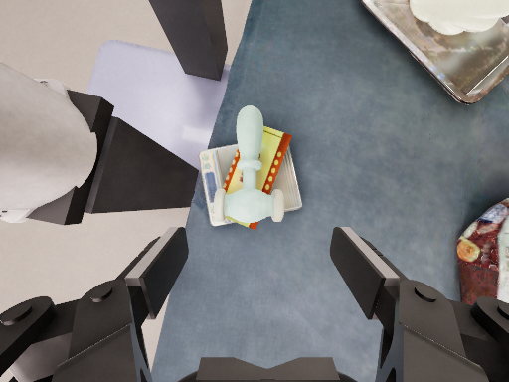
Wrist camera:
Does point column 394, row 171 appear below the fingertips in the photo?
no
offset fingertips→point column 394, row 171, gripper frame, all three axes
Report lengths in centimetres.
20.1 cm to the right, 0.5 cm up, 15.0 cm forward
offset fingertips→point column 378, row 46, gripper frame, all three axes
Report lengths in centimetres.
18.8 cm to the right, 18.5 cm up, 22.9 cm forward
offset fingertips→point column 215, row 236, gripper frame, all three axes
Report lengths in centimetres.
5.7 cm to the left, 7.5 cm down, 10.6 cm forward
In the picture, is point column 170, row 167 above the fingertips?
yes
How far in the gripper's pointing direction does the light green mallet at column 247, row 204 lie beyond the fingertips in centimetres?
~5.6 cm
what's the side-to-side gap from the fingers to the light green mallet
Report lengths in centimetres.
1.0 cm to the left
